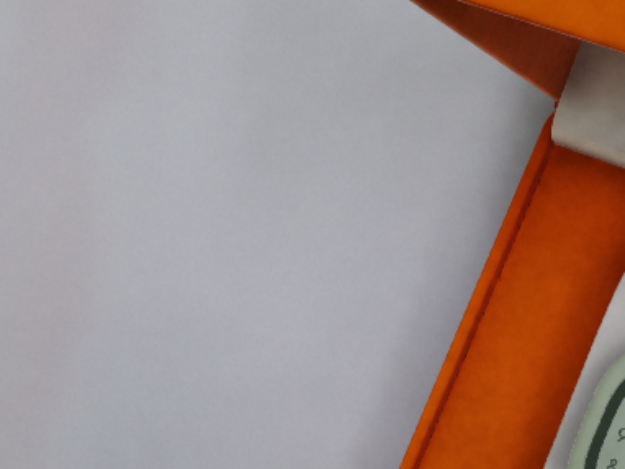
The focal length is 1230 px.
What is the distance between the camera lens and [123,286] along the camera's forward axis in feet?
1.05

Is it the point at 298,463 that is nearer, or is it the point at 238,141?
the point at 298,463

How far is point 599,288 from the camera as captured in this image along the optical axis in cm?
24.4

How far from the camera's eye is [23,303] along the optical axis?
32.5 centimetres

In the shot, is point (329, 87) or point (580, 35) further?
point (329, 87)

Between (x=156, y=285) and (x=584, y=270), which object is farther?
(x=156, y=285)

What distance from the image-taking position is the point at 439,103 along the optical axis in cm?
30.5

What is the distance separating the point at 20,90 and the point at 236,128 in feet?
0.21

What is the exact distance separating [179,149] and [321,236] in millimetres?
46

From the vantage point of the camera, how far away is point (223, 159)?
1.049 feet

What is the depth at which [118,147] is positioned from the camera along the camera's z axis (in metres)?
0.33

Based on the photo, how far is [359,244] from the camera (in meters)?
0.30

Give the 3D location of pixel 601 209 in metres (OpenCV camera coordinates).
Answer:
(0.058, -0.005, 0.246)

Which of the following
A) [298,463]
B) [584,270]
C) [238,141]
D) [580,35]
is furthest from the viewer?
[238,141]

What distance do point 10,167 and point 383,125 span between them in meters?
0.10

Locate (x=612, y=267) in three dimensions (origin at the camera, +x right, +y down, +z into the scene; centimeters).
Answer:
(6.0, 0.6, 24.3)

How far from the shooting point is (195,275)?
0.32m

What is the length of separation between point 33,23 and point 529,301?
16.7 cm

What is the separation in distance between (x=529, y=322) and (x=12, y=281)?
0.15 metres

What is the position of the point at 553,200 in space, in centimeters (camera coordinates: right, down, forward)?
(4.9, -0.7, 25.0)

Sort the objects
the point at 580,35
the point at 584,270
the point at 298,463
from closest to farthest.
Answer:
the point at 580,35, the point at 584,270, the point at 298,463

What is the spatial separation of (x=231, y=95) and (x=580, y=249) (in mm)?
114

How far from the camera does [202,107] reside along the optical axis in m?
0.32
